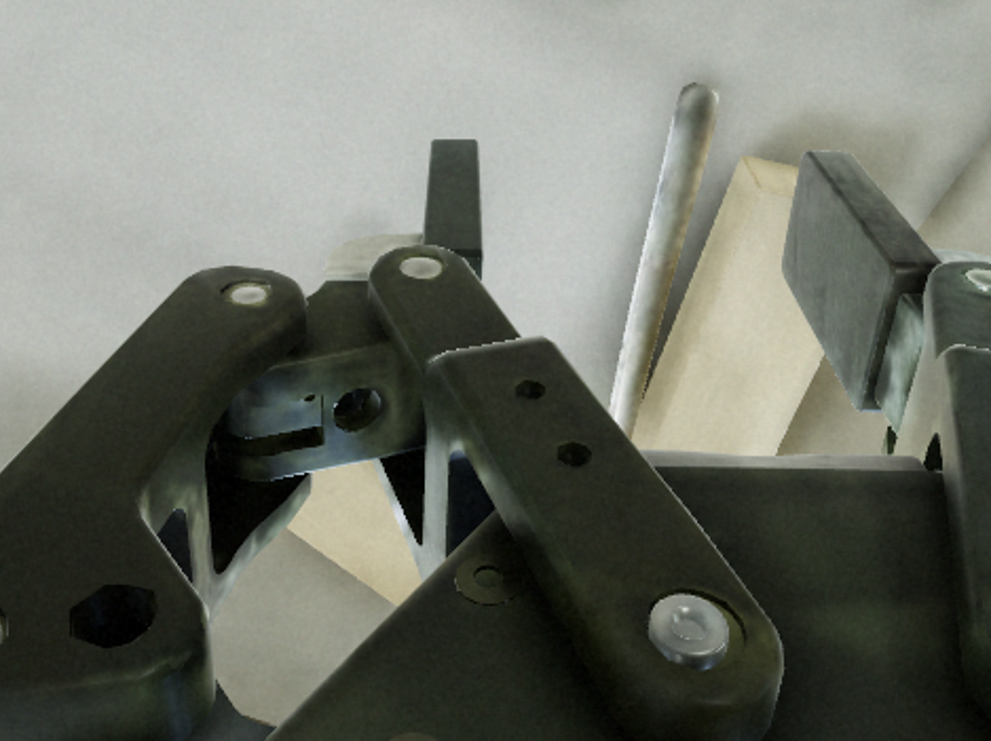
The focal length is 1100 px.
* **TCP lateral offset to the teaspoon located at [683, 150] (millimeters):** 15 right
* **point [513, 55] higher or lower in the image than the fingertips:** higher
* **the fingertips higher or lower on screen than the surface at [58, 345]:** higher
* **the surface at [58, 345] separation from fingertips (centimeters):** 13
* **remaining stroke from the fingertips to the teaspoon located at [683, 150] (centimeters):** 3
